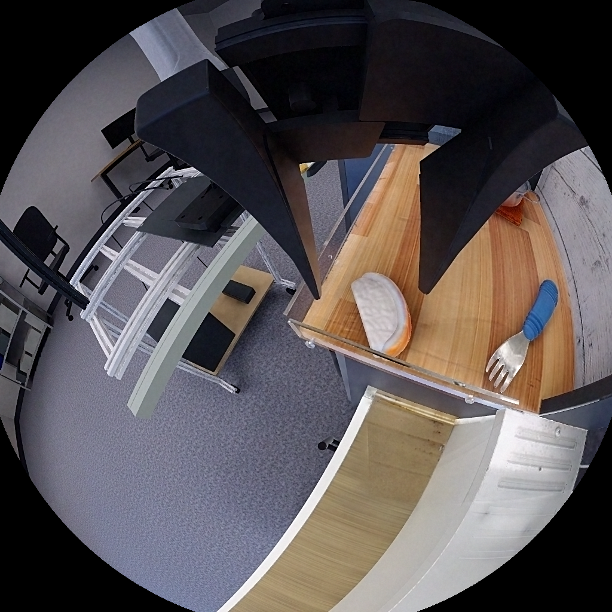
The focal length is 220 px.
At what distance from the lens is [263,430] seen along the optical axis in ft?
2.203

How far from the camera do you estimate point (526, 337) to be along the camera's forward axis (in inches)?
4.29

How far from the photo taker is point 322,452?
601 millimetres

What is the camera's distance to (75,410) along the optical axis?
33.31 inches

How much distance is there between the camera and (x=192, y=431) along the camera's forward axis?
0.704 metres

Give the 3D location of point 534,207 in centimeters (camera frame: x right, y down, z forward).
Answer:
(31.6, -13.6, 17.2)

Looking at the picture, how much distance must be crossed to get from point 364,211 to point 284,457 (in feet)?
2.377

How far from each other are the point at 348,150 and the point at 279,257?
3.166 feet

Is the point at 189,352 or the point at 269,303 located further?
the point at 269,303

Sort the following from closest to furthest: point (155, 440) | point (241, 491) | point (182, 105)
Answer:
point (182, 105) < point (241, 491) < point (155, 440)

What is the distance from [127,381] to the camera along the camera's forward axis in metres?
0.876

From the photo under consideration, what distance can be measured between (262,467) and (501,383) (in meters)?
0.750

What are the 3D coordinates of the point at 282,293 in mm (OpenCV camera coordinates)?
(-96, -53, 927)

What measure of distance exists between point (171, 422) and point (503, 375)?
1035 millimetres

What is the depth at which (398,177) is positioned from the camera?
235 millimetres

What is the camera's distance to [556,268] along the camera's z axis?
129mm

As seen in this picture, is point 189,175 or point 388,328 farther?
point 189,175

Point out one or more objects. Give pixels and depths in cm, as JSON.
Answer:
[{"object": "fork", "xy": [517, 352], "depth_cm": 10.9}]
